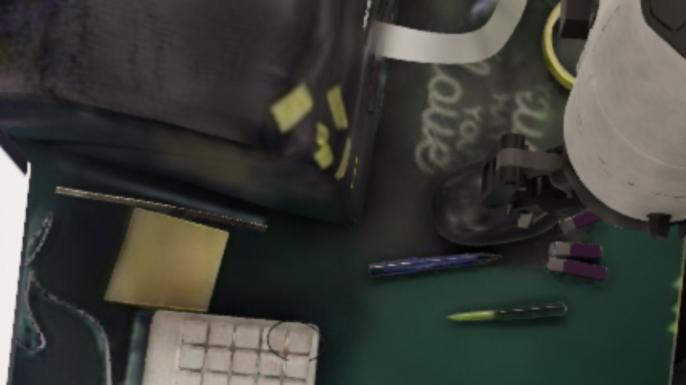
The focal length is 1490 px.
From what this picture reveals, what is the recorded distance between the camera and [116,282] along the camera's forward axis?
1122 millimetres

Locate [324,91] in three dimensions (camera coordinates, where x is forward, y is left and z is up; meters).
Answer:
(0.998, 0.012, 0.067)

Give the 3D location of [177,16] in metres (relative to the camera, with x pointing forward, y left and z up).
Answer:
(0.996, 0.107, 0.115)

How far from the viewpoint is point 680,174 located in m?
0.61

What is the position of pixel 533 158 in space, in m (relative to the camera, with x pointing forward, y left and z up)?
(0.744, -0.095, 0.017)

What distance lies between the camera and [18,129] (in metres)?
1.11

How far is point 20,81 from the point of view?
3.328 ft

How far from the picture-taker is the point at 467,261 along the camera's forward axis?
1125mm

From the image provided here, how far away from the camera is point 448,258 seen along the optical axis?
1.12 m

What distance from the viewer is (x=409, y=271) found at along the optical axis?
44.20 inches

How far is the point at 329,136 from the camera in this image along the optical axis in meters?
1.00

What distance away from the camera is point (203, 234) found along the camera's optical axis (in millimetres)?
1132
